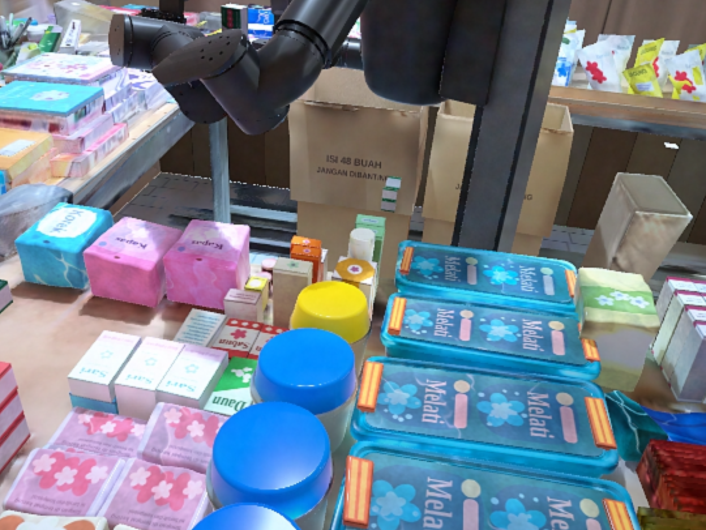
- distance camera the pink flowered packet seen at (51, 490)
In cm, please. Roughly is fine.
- 57cm.
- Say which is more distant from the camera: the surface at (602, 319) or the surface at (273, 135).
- The surface at (273, 135).
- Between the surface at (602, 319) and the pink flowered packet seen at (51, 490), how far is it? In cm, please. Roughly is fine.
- 62cm.
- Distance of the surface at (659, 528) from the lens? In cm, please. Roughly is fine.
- 56cm.
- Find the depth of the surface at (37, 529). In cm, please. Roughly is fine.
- 53cm.
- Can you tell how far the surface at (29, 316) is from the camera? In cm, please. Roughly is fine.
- 84cm.
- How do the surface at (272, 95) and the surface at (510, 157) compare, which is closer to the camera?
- The surface at (272, 95).
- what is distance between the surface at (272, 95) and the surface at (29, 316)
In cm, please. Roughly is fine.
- 45cm.
